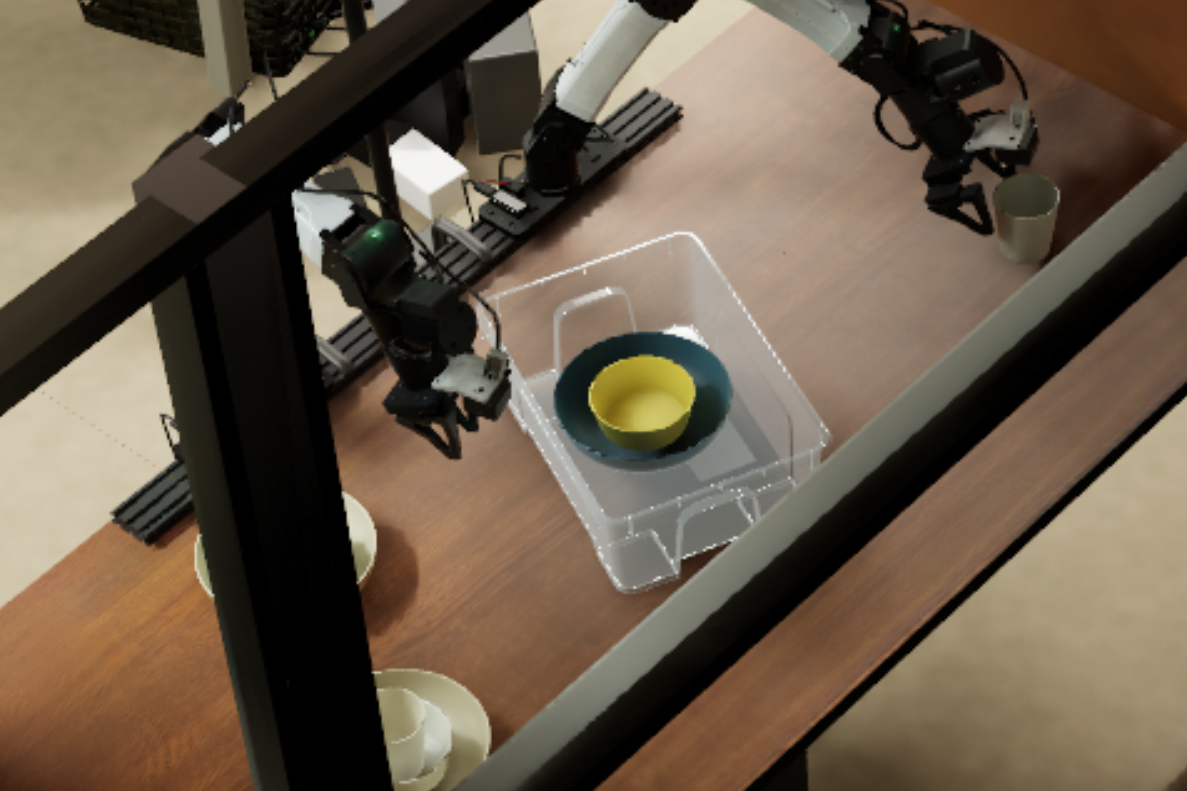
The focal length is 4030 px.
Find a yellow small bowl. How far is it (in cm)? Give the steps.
Position in the image: (652, 400)
Endpoints: (591, 404), (692, 404)
Size in the image = 692 - 591 = 101 px
True size: about 11.4 cm
Distance from the camera = focal length * true size / size in the image = 4030 * 11.4 / 101 = 454.9 cm
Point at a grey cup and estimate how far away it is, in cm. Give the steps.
Position in the image: (1018, 230)
Endpoints: (1026, 175), (1026, 264)
Size in the image = 264 - 175 = 89 px
True size: about 10.3 cm
Distance from the camera = focal length * true size / size in the image = 4030 * 10.3 / 89 = 466.4 cm
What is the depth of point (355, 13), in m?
4.356
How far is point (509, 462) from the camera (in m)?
4.540
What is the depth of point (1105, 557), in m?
5.366
